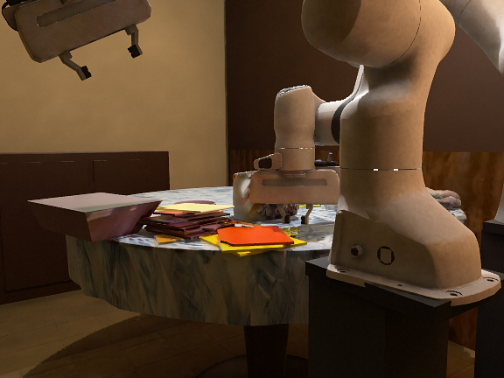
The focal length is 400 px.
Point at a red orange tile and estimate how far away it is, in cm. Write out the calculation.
Position in the image: (231, 236)
Opposite edges: (218, 237), (286, 235)
Span in the image = √((286 - 218)² + (237 - 235)²) = 68 px
Physical span ≈ 12.9 cm
Depth = focal length · physical span / span in the image = 400 · 12.9 / 68 = 75.9 cm
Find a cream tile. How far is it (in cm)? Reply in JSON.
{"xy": [178, 207], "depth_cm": 88.7}
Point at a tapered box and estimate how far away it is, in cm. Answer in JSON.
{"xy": [73, 219], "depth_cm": 78.5}
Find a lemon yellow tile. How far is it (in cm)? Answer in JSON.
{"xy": [243, 248], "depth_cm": 68.2}
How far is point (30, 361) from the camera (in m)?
1.641
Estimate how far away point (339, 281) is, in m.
0.522
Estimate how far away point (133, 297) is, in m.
0.785
